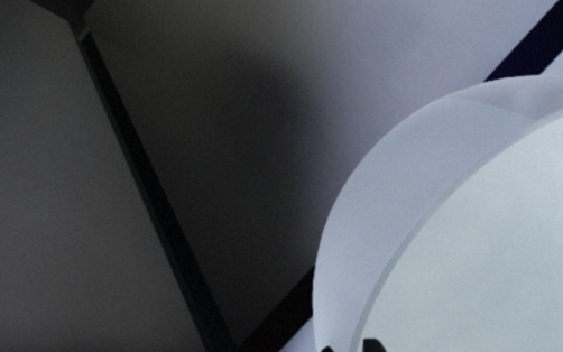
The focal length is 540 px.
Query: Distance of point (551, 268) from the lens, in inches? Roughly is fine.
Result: 7in
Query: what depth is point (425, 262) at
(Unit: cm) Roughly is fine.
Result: 17cm
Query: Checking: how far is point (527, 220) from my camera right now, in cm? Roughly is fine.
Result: 17cm
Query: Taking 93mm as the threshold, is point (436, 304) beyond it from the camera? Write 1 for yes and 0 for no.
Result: 1
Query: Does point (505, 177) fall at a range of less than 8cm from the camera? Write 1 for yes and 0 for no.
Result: 0
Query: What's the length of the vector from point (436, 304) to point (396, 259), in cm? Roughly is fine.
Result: 9cm
